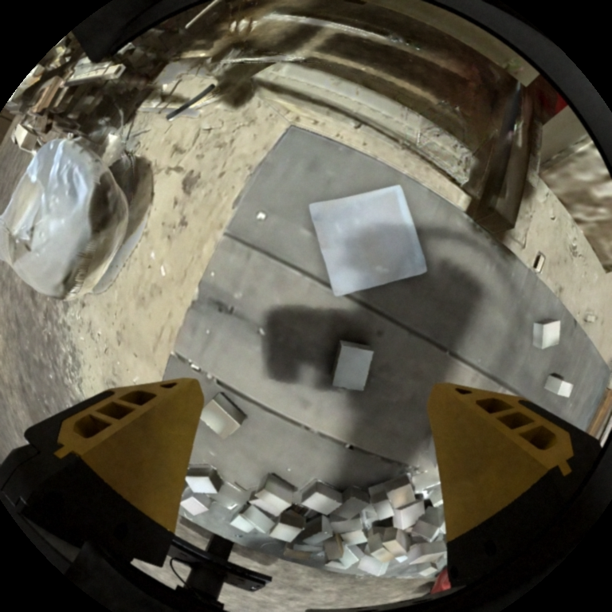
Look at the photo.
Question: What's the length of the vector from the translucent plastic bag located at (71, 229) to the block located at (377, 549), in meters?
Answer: Close to 0.503m.

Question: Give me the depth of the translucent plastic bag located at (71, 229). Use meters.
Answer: Roughly 0.190m from the viewpoint.

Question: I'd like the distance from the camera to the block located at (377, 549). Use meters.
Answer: The block located at (377, 549) sits about 0.173m away.

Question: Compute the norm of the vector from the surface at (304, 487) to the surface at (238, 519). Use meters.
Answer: They're about 0.097m apart.

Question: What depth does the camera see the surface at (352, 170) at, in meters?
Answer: I'd estimate 0.198m.

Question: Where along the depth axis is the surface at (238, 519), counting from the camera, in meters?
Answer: About 0.213m.

